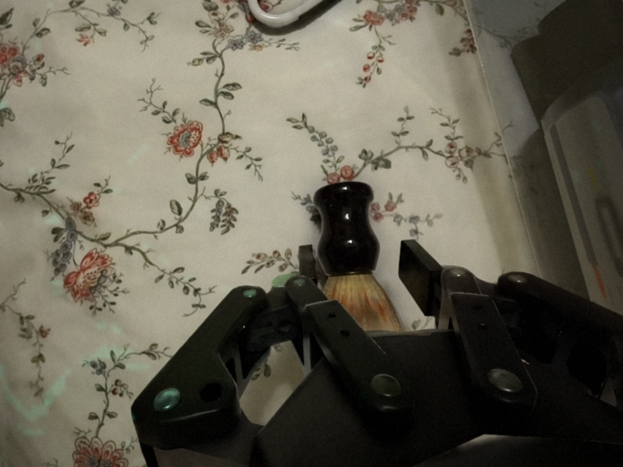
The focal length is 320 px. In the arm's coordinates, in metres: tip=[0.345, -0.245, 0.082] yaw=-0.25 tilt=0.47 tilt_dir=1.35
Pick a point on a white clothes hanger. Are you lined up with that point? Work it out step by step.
White clothes hanger: at (252, 4)
Spot straight below the gripper: (352, 258)
Gap right in the image ≈ -0.052 m
Gap up in the image ≈ 0.184 m
Image right, in the arm's axes = (cos(yaw), sin(yaw)) = (cos(-0.25), sin(-0.25)) = (0.969, -0.247)
Image up, in the arm's axes = (-sin(yaw), cos(yaw)) = (0.247, 0.969)
Move = gap right × image right + gap up × image up = -0.052 × (0.969, -0.247) + 0.184 × (0.247, 0.969) = (-0.005, 0.191) m
Target = tip + move = (0.345, -0.245) + (-0.005, 0.191) = (0.340, -0.054) m
Distance to move = √((-0.005)² + 0.191²) = 0.191 m
Lined up (within 0.02 m)? 0.191 ≥ 0.02, so no
